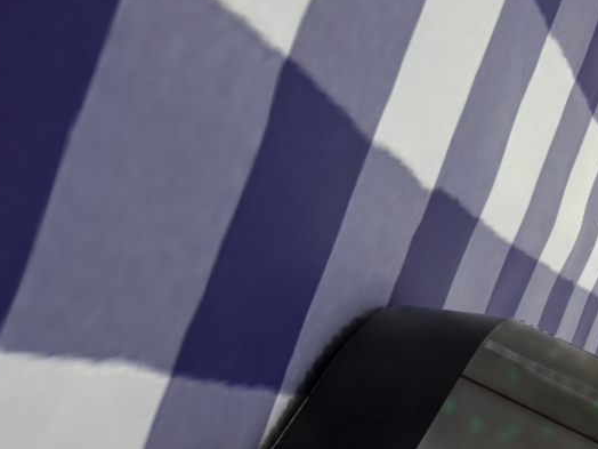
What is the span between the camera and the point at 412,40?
0.193m

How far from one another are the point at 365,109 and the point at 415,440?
5.2 centimetres

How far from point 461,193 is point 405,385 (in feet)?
0.209

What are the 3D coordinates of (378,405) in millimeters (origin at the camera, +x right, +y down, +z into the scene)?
(13, 29, 194)

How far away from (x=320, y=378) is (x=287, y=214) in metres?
0.050

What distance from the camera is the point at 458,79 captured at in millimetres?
221

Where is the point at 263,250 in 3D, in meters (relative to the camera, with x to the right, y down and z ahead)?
(-0.005, 0.004, 0.167)

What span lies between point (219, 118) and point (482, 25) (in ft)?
0.305

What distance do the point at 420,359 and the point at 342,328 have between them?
0.061 feet

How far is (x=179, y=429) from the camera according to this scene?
0.162 m

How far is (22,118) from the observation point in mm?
110

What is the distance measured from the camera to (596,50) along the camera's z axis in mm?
315

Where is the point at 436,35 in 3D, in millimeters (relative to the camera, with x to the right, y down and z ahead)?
(23, -31, 202)

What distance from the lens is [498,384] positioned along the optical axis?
0.194m

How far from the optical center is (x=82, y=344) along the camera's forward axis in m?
0.133

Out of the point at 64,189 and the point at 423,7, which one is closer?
the point at 64,189

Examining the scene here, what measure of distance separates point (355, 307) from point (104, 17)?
0.109 meters

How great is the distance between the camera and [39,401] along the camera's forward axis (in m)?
0.128

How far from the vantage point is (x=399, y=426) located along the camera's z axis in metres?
0.189
